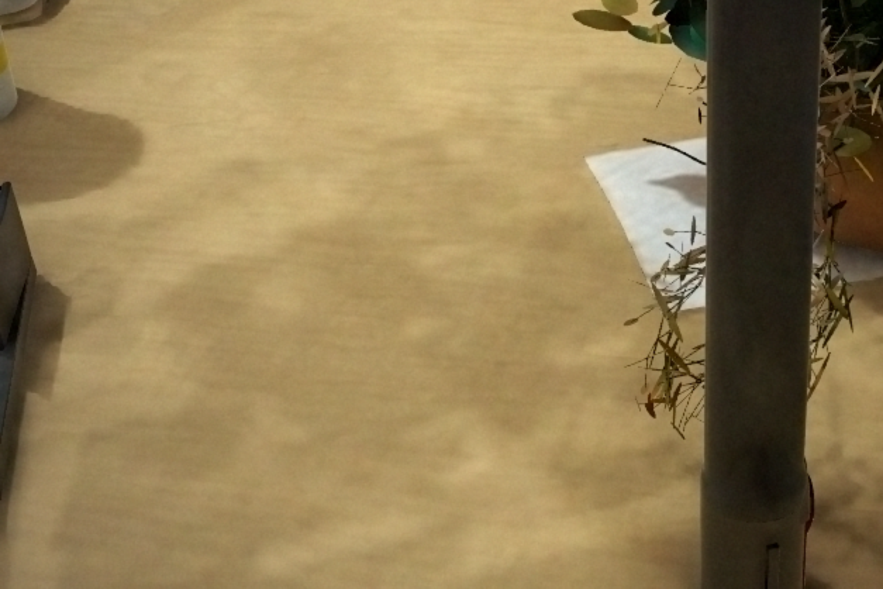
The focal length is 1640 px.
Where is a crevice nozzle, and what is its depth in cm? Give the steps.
Pixel: (763, 443)
Edge pixels: (705, 249), (812, 251)
Apparent span = sqrt((812 - 705)^2 + (251 - 249)^2) = 107 px
Physical span: about 3.1 cm
Depth = focal length * physical span / apparent span = 1640 * 3.1 / 107 = 47.5 cm
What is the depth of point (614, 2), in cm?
71.5
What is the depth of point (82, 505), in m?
0.614
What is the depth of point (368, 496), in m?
0.610
